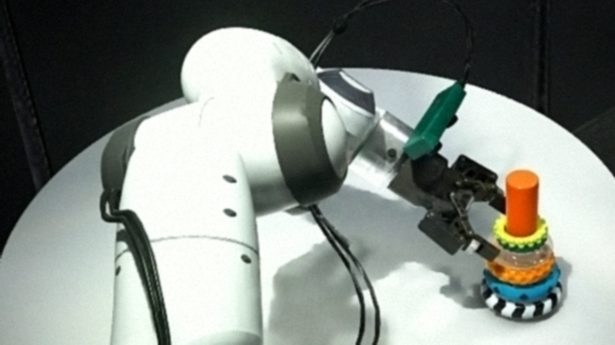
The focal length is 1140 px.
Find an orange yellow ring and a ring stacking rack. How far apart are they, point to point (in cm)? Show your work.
Orange yellow ring: pixel (539, 275), depth: about 144.5 cm
Ring stacking rack: pixel (517, 181), depth: about 140.6 cm
Gap across the image: about 12.6 cm
Depth gap = 144.5 - 140.6 = 3.9 cm
Total distance = sqrt(gap across the image^2 + depth gap^2) = sqrt(12.6^2 + 3.9^2) = 13.2 cm
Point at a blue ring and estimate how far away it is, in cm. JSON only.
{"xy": [518, 294], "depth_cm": 145.3}
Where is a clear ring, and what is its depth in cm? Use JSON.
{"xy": [529, 262], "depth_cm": 143.3}
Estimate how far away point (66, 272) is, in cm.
160.2
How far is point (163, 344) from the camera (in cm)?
75.8
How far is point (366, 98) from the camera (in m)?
1.359
